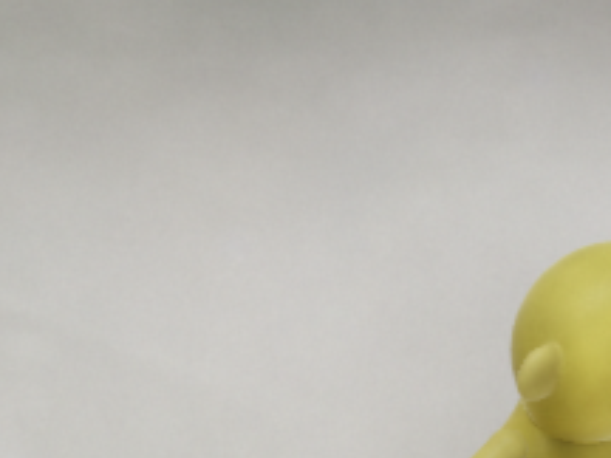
### I'd like the distance from the camera to pixel 479,326.
I'd say 1.42 meters.

### depth of pixel 504,103
1.47 meters or so.

### How far from pixel 120,408 is pixel 479,326?
Roughly 0.09 meters.

### Quick one: depth of pixel 224,315?
Approximately 1.42 meters.

### What distance is pixel 569,383 from the camera at?
The depth is 1.33 meters.

### What's the distance from my viewpoint to pixel 264,35?
About 1.48 meters.

### How far away does pixel 312,286 sit from the point where this was shot?
About 1.43 meters from the camera.

